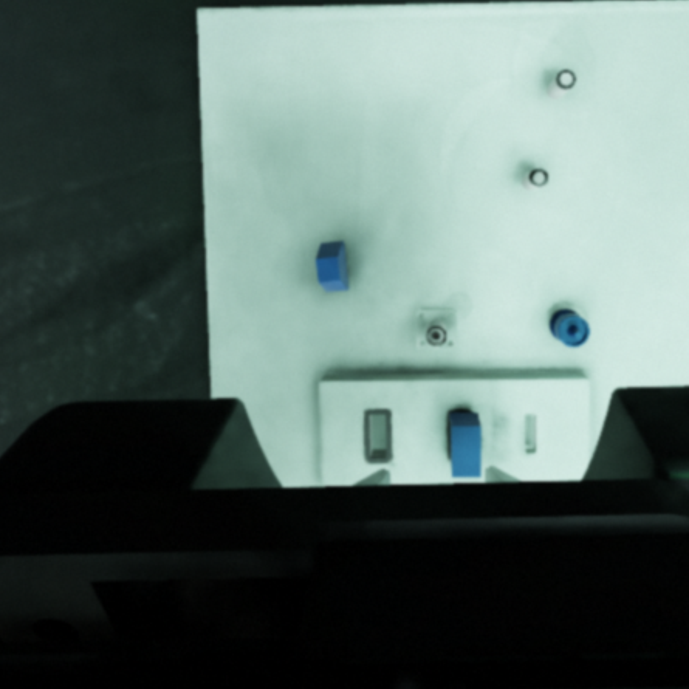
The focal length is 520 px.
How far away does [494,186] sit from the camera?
0.685ft

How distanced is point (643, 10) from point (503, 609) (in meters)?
0.242

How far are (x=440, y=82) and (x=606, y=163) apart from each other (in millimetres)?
80

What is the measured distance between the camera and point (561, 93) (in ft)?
0.607

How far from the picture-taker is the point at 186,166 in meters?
0.237

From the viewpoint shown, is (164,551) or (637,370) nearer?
(164,551)

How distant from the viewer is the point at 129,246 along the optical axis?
0.251 meters

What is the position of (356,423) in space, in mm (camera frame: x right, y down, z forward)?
(8, 31, 236)

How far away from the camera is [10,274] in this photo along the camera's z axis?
0.865 ft

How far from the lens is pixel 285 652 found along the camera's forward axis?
42 mm

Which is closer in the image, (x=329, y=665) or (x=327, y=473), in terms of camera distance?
(x=329, y=665)

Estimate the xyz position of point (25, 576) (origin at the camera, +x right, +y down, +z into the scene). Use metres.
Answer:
(-0.021, 0.015, 0.044)

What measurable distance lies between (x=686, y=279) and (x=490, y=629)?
8.83 inches

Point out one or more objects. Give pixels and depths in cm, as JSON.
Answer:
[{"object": "small blue block", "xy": [330, 259], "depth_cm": 20.4}]

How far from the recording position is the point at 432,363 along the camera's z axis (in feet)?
0.763

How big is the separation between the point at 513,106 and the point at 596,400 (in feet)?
0.442

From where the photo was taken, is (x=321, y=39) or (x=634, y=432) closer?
(x=634, y=432)

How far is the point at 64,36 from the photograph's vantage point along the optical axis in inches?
9.17
